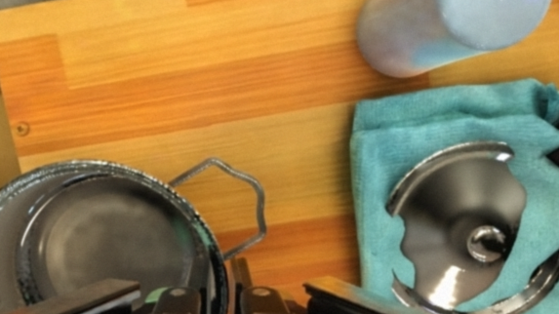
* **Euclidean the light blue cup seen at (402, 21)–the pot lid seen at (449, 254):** 0.12 metres
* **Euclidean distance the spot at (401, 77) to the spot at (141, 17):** 0.14 metres
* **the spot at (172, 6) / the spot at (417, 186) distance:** 0.15 metres
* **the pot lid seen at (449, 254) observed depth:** 0.21 metres
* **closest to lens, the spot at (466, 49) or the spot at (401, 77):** the spot at (466, 49)
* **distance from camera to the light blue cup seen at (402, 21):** 0.17 metres
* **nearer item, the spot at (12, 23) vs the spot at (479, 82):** the spot at (12, 23)
